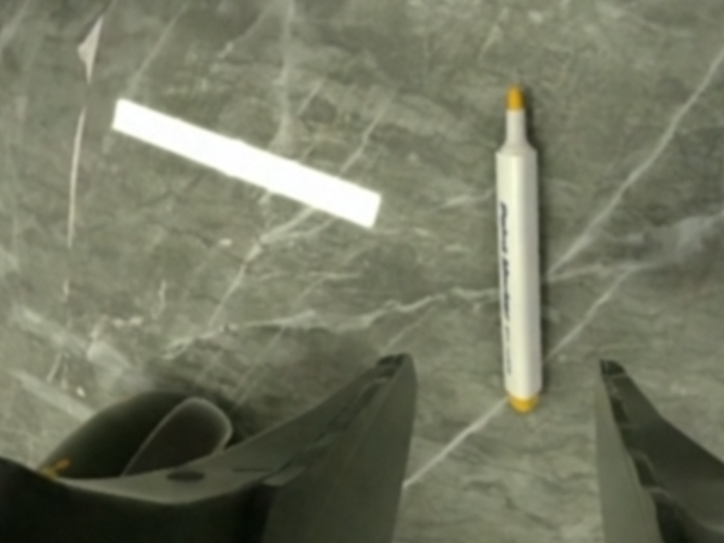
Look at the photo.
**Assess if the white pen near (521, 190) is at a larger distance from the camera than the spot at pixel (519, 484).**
Nope

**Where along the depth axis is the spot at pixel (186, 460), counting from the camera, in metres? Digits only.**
0.164

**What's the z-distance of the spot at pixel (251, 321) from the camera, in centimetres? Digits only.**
25.1

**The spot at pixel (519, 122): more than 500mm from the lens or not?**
Nope

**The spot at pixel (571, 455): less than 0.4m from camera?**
Yep

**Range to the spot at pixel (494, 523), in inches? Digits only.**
10.1

